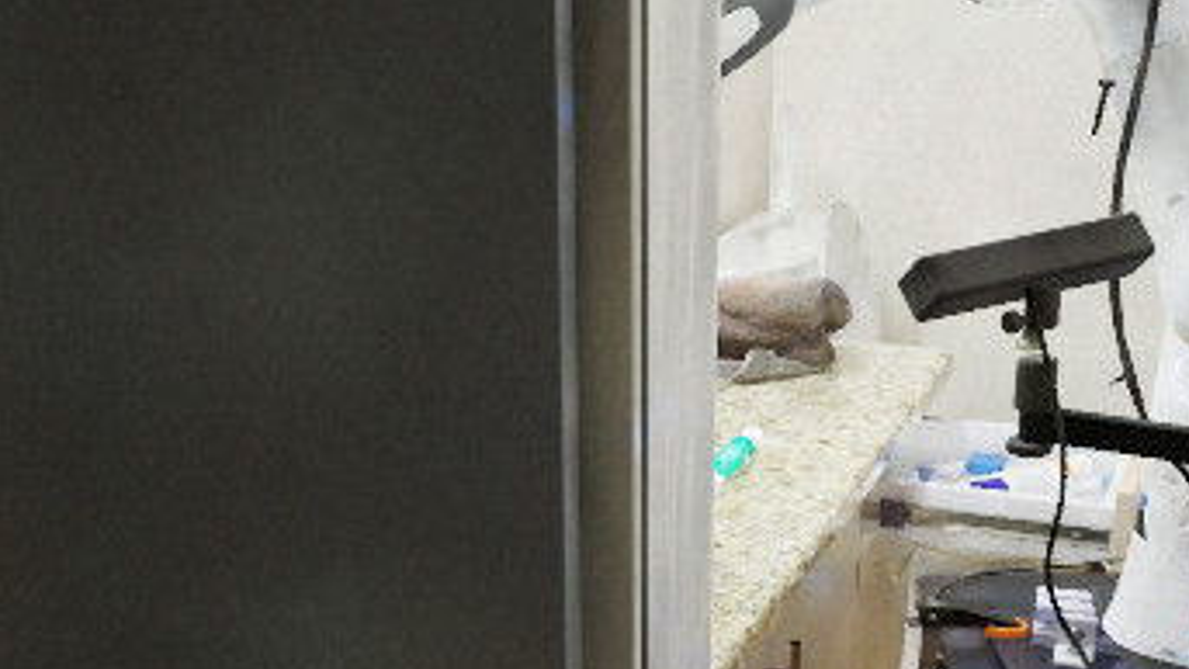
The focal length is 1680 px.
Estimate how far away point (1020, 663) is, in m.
1.59
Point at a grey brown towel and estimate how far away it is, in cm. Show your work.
Position in the image: (792, 324)
Edges: (783, 277), (783, 380)
Size in pixels = 380 - 277 = 103 px
Actual size ≈ 12.5 cm
Distance = focal length * actual size / size in pixels = 1680 * 12.5 / 103 = 203.9 cm
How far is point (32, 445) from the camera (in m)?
1.04
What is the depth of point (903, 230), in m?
3.22
